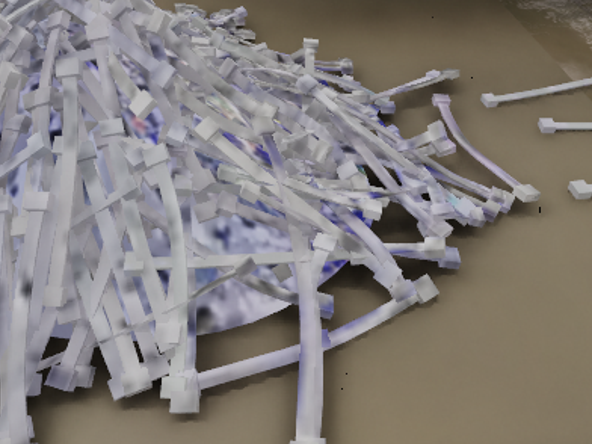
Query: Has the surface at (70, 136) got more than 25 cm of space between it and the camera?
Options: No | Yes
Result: No
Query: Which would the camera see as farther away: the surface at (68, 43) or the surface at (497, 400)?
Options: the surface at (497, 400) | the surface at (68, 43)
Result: the surface at (68, 43)
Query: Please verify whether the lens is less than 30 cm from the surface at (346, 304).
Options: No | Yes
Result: Yes
